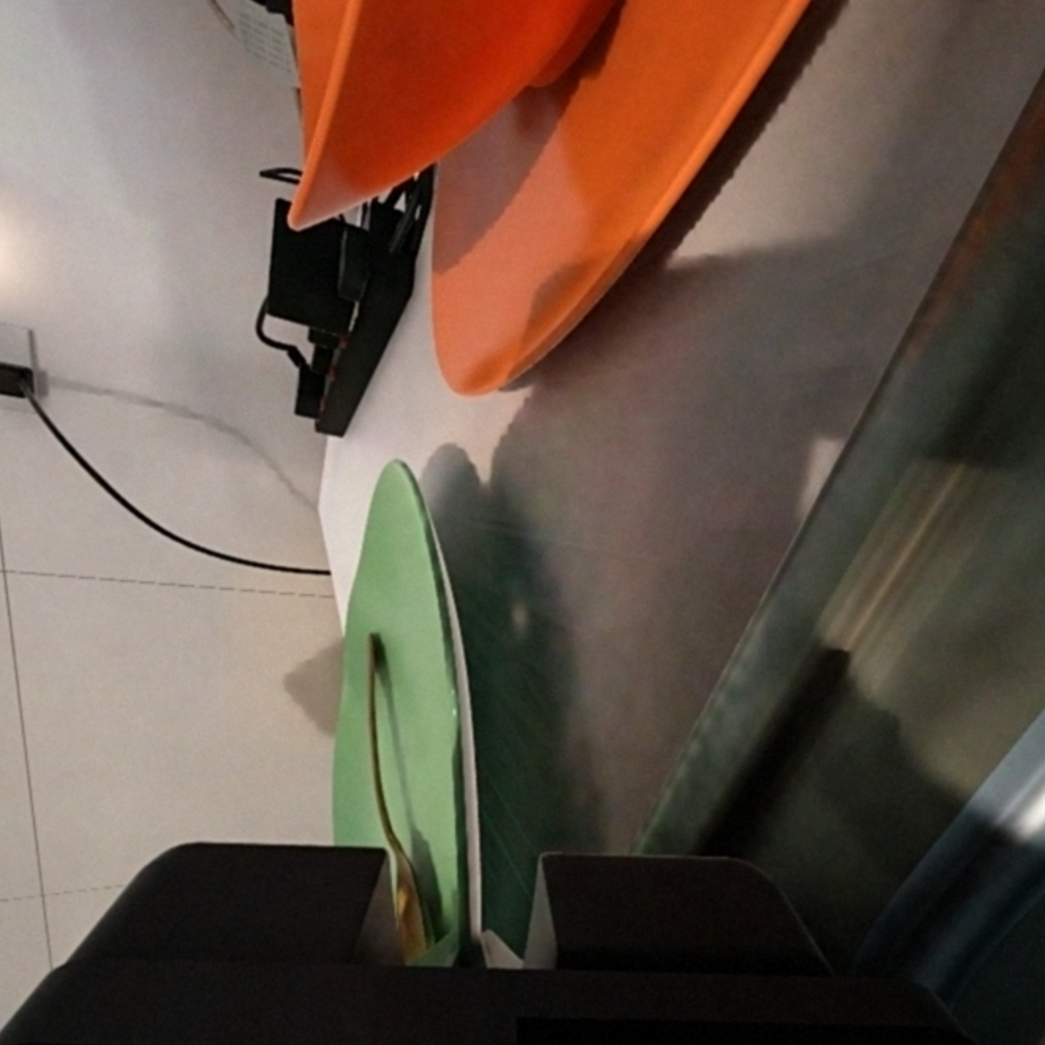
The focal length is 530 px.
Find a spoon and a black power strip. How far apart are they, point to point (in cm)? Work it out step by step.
Spoon: at (413, 946), depth ~ 19.1 cm
Black power strip: at (354, 326), depth ~ 37.3 cm
Offset across the image ~ 32.3 cm
Depth offset = 37.3 - 19.1 = 18.2 cm
Distance = sqrt(offset across the image**2 + depth offset**2) = sqrt(32.3**2 + 18.2**2) = 37.1 cm
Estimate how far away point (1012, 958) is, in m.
0.070
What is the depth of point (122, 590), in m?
0.733
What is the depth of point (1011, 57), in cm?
6.7
